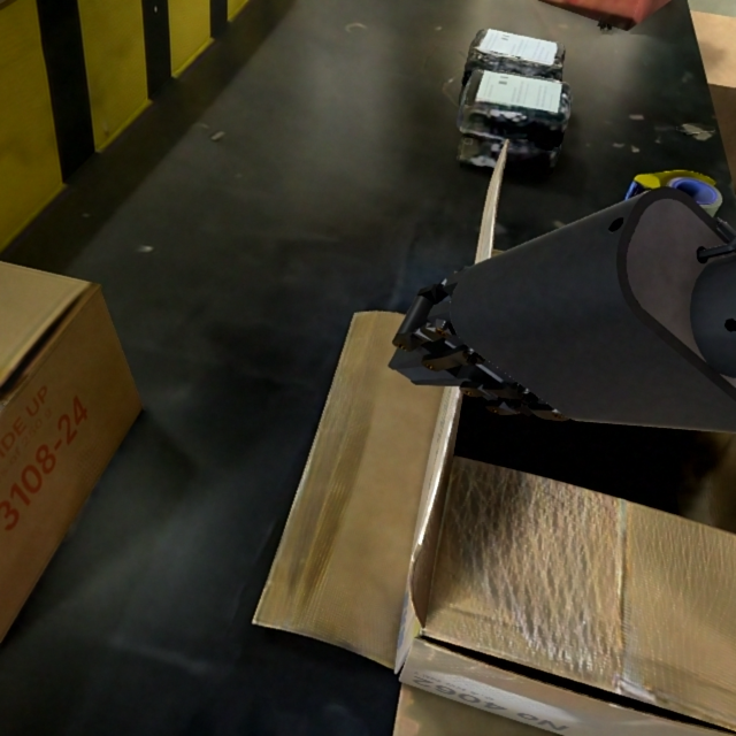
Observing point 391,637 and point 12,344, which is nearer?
point 12,344

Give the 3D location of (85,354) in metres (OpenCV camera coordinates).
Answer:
(-0.274, -0.013, 0.576)

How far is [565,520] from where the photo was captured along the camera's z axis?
47.2 centimetres

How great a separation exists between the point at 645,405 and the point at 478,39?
1157mm

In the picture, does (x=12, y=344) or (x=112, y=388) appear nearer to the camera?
(x=12, y=344)

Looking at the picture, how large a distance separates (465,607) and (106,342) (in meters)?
0.43

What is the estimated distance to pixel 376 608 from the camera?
575 mm

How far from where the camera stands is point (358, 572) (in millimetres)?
588

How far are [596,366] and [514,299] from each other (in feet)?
0.12

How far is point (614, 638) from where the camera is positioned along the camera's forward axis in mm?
427

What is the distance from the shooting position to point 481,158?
108.6 centimetres

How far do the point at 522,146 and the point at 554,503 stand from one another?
2.565 feet

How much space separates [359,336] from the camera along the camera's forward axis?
0.80 metres

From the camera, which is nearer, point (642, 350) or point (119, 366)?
point (642, 350)

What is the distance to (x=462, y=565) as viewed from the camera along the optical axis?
45.3 cm

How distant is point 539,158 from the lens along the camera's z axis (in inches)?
42.29

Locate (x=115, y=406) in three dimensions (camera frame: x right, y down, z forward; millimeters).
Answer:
(-281, 43, 659)

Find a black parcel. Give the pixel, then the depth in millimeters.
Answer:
(541, 119), 1008 millimeters
